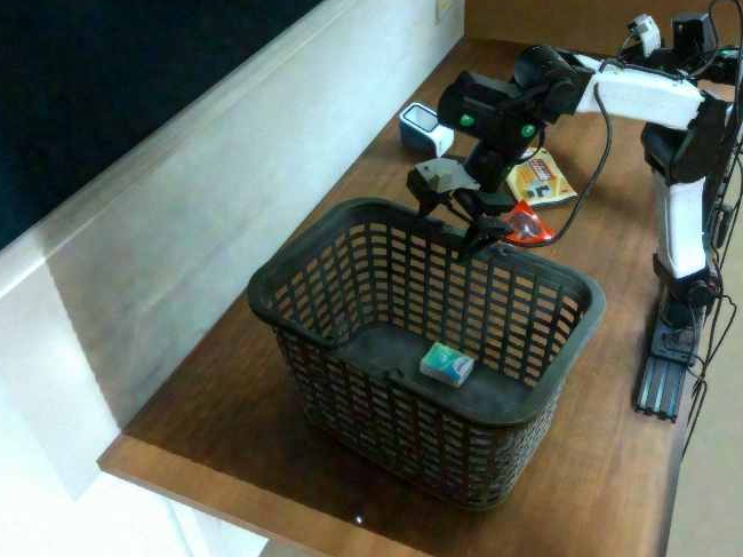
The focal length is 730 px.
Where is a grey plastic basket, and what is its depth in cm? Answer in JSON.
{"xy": [473, 419], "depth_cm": 81.2}
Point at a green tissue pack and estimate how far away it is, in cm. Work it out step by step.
Pixel: (445, 364)
Edge pixels: (425, 355), (468, 374)
Apparent span = √((468 - 425)² + (374 - 355)²) = 47 px
Physical span ≈ 7.5 cm
Depth = focal length · physical span / apparent span = 730 · 7.5 / 47 = 116.5 cm
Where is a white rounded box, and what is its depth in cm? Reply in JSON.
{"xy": [428, 142], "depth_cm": 170.6}
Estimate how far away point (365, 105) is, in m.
1.724
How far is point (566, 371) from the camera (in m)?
0.859
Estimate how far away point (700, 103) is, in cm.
93.0
